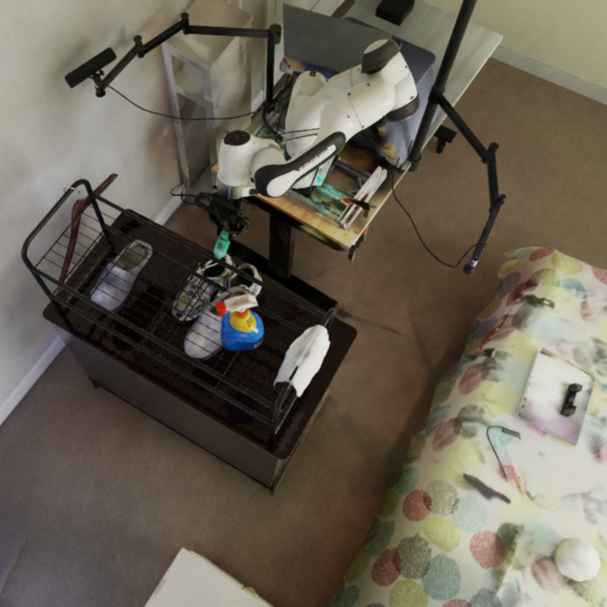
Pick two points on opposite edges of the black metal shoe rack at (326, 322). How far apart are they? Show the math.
Real span ≈ 34.6 cm
Edge pixels: (142, 351), (200, 248)
Span in the image = √((200 - 142)² + (351 - 248)²) = 118 px
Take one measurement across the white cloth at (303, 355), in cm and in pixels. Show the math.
Real span ≈ 16.9 cm
Edge pixels: (291, 384), (318, 324)
Span in the image = √((318 - 291)² + (384 - 324)²) = 66 px
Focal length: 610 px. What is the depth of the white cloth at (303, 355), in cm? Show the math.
Distance = focal length × real span / span in the image = 610 × 16.9 / 66 = 156.2 cm
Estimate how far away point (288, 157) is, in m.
2.078
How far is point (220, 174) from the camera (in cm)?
166.5
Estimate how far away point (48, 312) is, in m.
1.995
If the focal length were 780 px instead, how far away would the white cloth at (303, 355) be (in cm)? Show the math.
Distance = focal length × real span / span in the image = 780 × 16.9 / 66 = 199.7 cm
